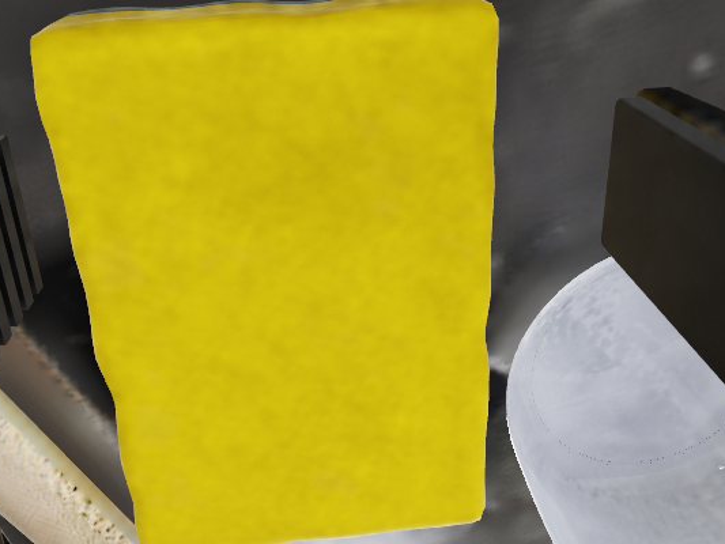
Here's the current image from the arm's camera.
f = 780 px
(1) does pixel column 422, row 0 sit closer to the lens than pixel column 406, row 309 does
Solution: Yes
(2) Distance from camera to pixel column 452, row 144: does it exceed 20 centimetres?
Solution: No
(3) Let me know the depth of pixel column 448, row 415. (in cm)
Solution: ~15.1 centimetres
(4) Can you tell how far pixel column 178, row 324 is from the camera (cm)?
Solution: ~13.7 centimetres
